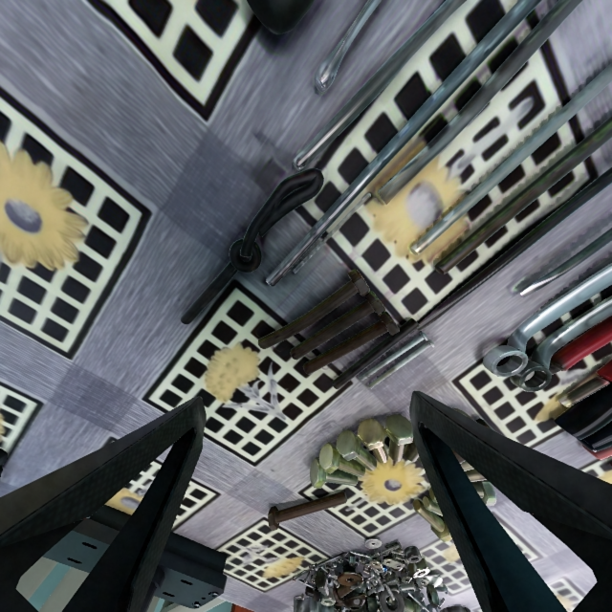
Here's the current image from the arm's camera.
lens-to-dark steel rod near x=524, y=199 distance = 108 millimeters.
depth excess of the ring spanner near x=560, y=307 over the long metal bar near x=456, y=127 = 37 millimeters.
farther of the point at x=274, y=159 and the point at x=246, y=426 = The point at x=246, y=426.
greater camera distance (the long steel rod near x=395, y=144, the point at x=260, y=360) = The point at x=260, y=360.
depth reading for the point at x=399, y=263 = 128 millimeters.
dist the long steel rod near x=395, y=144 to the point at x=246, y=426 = 224 millimeters.
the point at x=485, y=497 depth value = 183 millimeters.
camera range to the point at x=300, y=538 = 240 millimeters.
